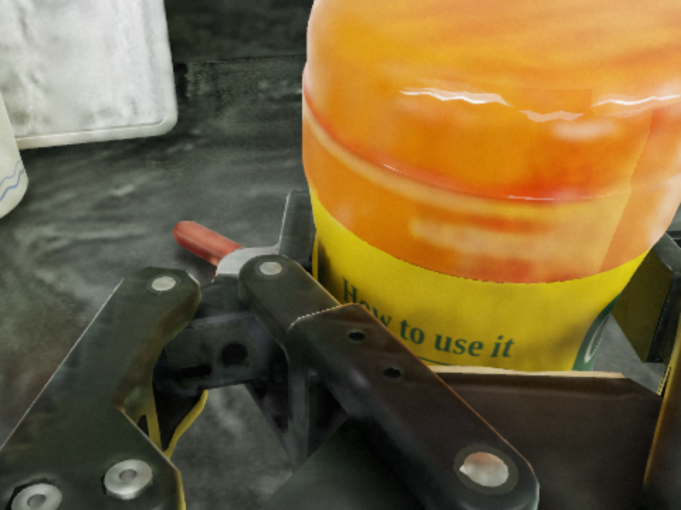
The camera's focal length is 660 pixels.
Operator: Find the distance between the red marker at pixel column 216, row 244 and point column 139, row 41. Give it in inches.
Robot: 5.9 inches
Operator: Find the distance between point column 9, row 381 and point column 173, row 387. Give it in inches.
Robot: 8.7 inches
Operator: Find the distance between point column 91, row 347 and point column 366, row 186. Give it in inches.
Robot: 2.0 inches
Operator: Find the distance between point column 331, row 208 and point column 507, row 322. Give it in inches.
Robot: 1.5 inches
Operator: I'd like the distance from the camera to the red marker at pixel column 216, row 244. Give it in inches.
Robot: 13.7 inches
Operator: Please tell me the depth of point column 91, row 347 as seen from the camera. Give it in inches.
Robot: 3.8 inches
